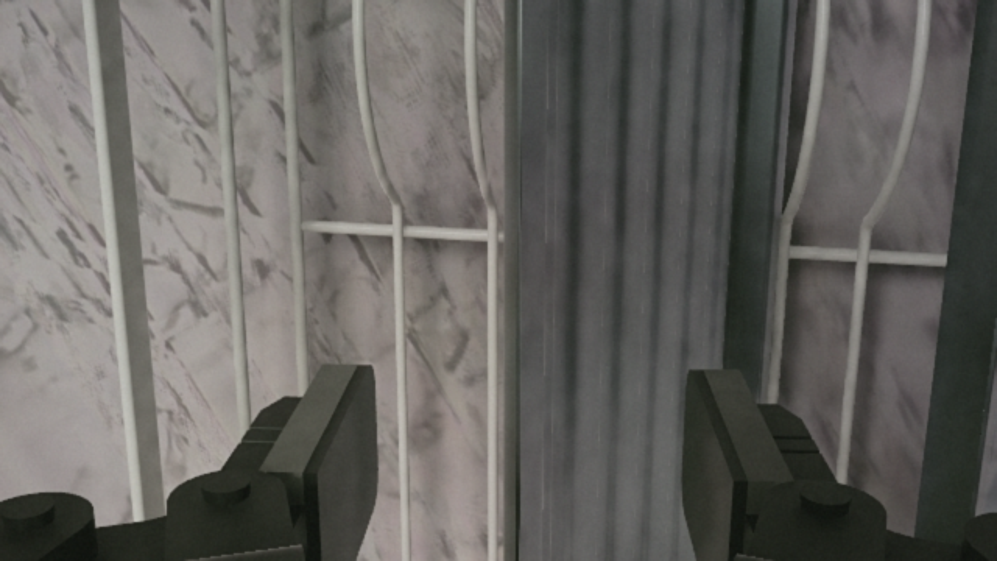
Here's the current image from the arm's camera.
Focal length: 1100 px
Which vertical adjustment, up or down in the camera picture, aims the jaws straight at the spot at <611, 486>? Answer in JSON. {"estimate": "down"}
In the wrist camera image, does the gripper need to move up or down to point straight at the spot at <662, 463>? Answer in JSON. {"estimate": "down"}
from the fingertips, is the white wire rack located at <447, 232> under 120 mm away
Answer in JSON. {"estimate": false}
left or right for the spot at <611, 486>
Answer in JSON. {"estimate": "right"}
